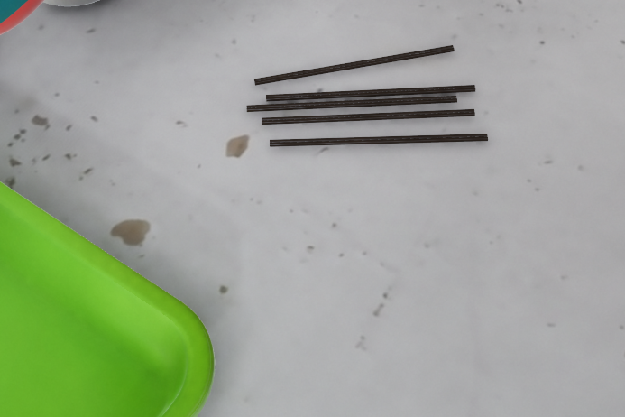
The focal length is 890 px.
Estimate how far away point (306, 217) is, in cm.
47.8
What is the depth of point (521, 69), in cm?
52.4
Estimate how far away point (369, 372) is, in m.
0.425
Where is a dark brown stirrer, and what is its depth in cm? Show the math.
Location: (433, 50)
Opposite edges: (254, 82), (453, 48)
Apparent span = sqrt((453 - 254)^2 + (82 - 48)^2) = 202 px
Real span: about 12.1 cm
Depth = focal length * real span / apparent span = 890 * 12.1 / 202 = 53.3 cm
